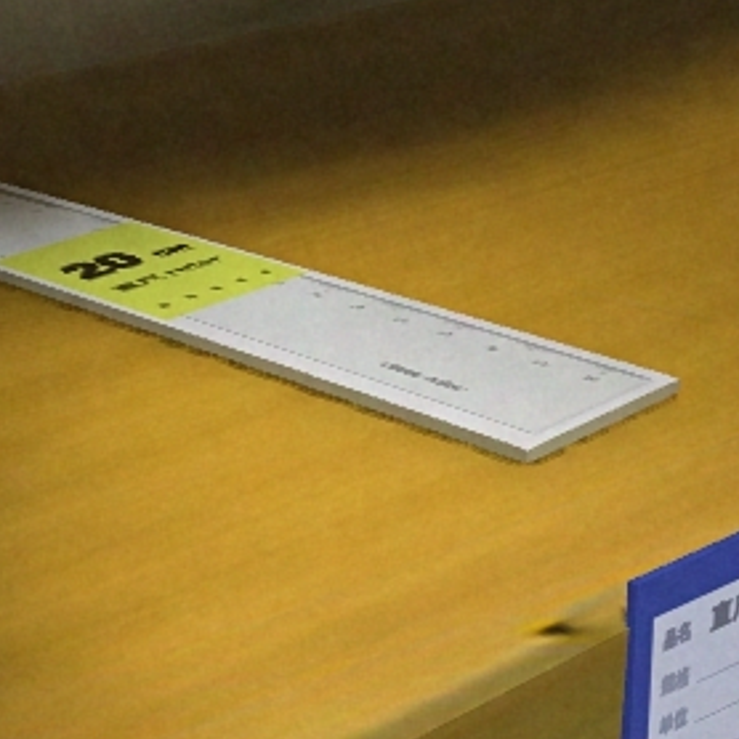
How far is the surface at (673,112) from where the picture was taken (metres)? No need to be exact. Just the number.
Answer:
0.47
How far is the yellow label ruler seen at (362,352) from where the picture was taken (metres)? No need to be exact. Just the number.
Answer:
0.32
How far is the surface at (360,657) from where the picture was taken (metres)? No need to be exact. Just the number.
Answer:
0.23
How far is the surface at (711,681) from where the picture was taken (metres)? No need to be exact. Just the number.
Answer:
0.25
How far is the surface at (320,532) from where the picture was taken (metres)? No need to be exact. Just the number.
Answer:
0.26
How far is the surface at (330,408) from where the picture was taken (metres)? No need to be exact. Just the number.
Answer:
0.30
